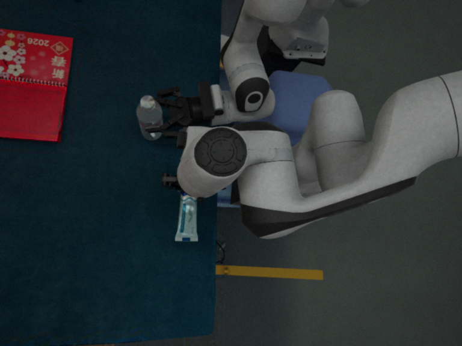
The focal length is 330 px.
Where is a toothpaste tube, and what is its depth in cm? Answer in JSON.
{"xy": [187, 212], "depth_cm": 74.7}
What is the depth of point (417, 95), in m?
0.418
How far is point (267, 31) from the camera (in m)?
1.146
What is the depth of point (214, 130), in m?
0.457
